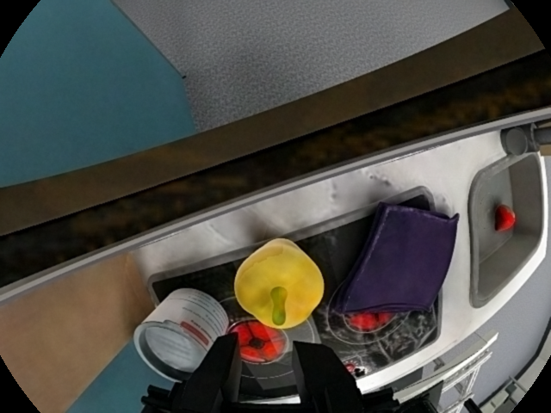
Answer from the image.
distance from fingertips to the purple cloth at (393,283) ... 11.8 cm
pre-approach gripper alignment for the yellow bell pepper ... right: 1.3 cm, up: 2.9 cm
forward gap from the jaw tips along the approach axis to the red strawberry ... 10.1 cm
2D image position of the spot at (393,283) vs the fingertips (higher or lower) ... higher
